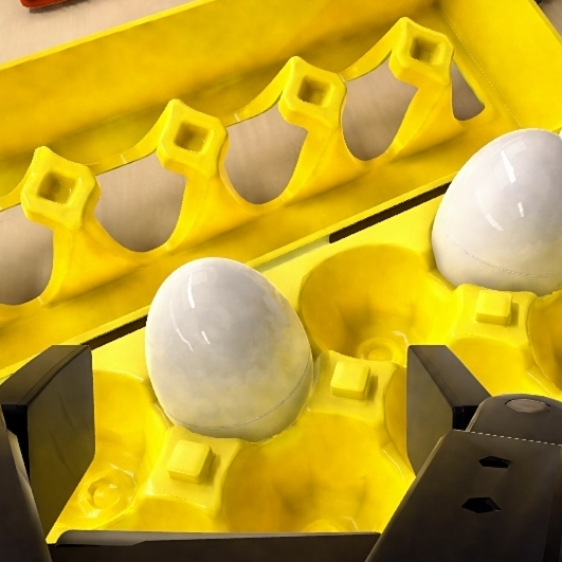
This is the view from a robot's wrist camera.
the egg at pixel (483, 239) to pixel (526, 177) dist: 21 millimeters
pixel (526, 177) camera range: 212 millimeters
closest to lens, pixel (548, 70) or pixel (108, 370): pixel (108, 370)
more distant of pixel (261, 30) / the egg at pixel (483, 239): pixel (261, 30)
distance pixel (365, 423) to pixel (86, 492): 86 millimeters
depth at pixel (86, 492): 222 millimeters
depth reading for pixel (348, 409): 200 millimeters
